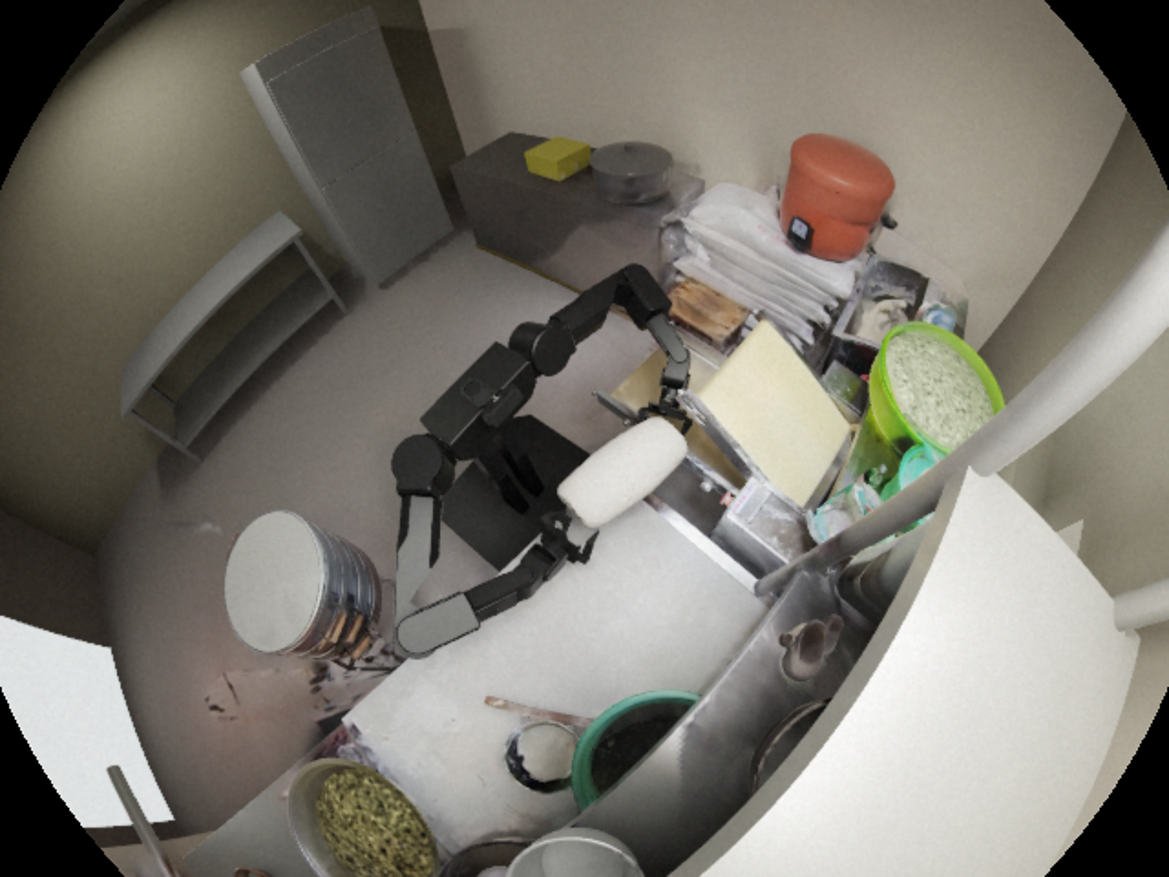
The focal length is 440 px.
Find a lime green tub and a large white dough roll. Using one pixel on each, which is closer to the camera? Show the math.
Lime green tub: pixel (886, 415), depth ≈ 87.4 cm
Large white dough roll: pixel (642, 466), depth ≈ 102.8 cm
Depths: 87.4 < 102.8
Answer: lime green tub
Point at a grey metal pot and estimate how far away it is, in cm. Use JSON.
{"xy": [614, 172], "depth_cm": 175.0}
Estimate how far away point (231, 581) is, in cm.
116.3
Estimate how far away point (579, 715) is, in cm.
88.2
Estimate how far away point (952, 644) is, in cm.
22.0
